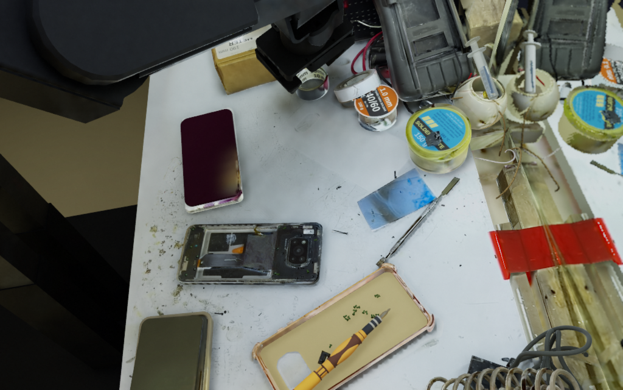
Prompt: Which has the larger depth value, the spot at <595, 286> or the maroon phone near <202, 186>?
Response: maroon phone near <202, 186>

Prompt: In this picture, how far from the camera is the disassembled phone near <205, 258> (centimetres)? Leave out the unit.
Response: 71.2

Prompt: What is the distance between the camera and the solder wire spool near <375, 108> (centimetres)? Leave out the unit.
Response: 76.3

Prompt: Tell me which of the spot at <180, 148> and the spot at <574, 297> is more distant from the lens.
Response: spot at <180, 148>

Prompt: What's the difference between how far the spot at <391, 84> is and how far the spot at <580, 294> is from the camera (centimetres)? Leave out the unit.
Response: 17.0

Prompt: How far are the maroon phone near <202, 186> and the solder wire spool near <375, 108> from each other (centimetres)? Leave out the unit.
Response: 23.4

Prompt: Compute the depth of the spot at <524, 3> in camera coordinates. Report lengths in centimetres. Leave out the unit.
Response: 65.9

